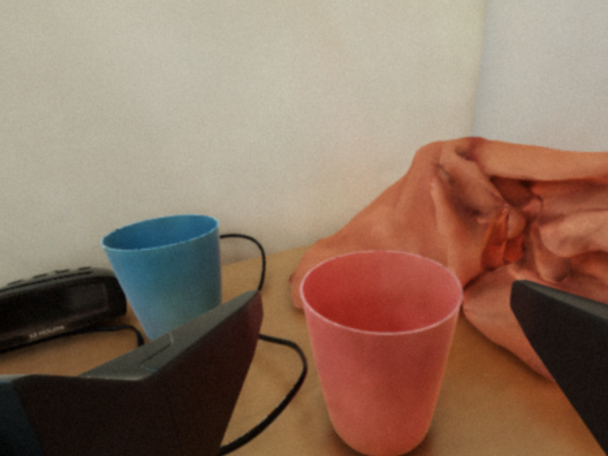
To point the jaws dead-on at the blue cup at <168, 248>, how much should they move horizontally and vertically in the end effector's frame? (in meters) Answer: The alignment correction needed for the blue cup at <168, 248> in the tool frame is 0.128 m left and 0.016 m down.
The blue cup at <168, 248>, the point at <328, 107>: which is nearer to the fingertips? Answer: It's the blue cup at <168, 248> that's closer.
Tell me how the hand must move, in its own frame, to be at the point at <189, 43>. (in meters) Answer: Move 0.167 m left, 0.139 m up and 0.251 m forward.
